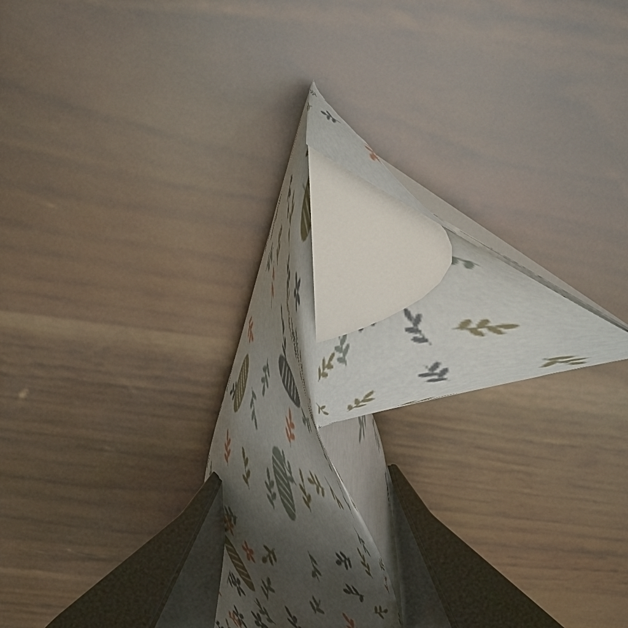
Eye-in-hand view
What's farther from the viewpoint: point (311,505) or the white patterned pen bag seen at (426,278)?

Point (311,505).

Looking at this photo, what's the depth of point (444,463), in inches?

7 in.

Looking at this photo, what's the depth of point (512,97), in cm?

12 cm.

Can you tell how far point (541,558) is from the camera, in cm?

19 cm.

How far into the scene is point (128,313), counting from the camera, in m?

0.15 m.

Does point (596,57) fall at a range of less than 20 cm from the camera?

Yes.

